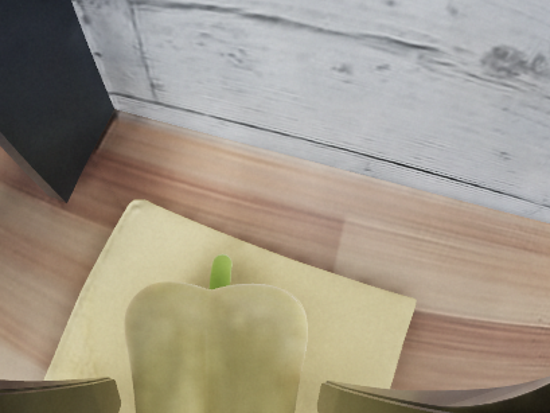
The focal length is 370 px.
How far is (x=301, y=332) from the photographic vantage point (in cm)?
8.0

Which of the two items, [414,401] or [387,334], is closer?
[414,401]

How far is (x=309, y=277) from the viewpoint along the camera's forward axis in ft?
0.402

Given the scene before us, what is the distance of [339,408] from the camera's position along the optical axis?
7.9 centimetres

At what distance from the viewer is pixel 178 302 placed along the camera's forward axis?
0.249 feet

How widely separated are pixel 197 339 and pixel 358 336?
0.209ft

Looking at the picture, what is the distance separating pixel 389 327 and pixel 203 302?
71mm

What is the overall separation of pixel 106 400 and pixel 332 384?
0.058 meters

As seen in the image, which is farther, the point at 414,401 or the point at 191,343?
the point at 191,343

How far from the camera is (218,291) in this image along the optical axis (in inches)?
3.16

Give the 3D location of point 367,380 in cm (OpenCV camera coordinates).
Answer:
(3.1, 5.8, 11.2)

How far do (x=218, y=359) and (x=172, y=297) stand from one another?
0.054ft

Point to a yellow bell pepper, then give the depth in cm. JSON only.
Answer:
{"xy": [219, 393], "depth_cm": 7.1}

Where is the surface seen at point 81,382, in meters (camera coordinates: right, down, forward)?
(-0.042, 0.042, 0.071)

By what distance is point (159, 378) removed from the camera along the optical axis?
0.233ft

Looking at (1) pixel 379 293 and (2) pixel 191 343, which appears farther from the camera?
(1) pixel 379 293

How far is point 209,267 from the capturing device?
120 mm

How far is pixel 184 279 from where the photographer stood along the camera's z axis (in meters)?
0.118
